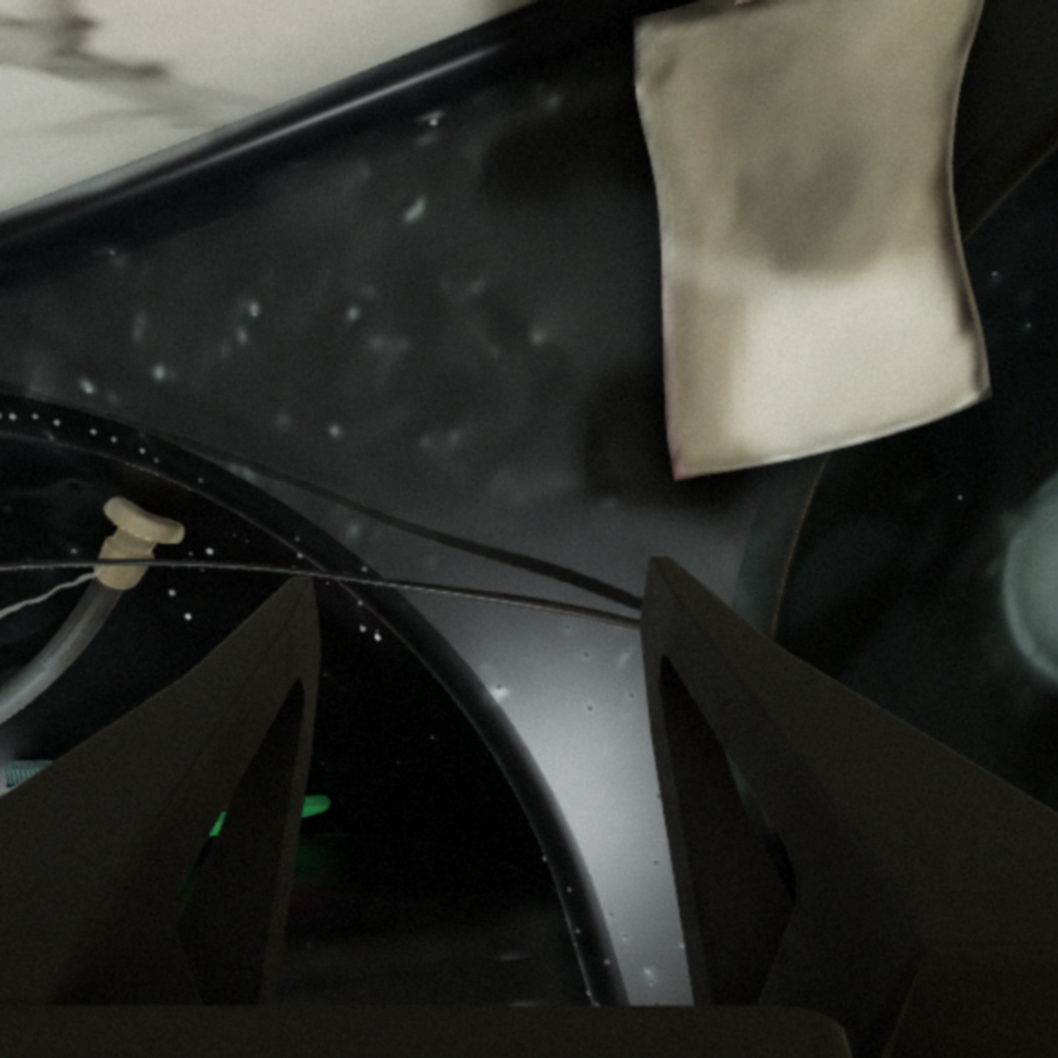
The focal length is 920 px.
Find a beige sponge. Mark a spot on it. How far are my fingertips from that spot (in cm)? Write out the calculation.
Where the fingertips would meet: pixel (479, 599), depth ≈ 13.8 cm
Beige sponge: pixel (864, 296), depth ≈ 23.4 cm
Ahead = object depth - fingertip depth = 23.4 - 13.8 = 9.6 cm
Right of the fingertips ≈ 9.8 cm
Down from the fingertips ≈ -6.9 cm
Distance = sqrt(ahead^2 + right^2 + down^2) = sqrt(9.6^2 + 9.8^2 + (-6.9)^2) = 15.4 cm
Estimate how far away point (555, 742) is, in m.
0.307
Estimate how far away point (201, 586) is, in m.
0.504
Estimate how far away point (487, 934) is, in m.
0.435
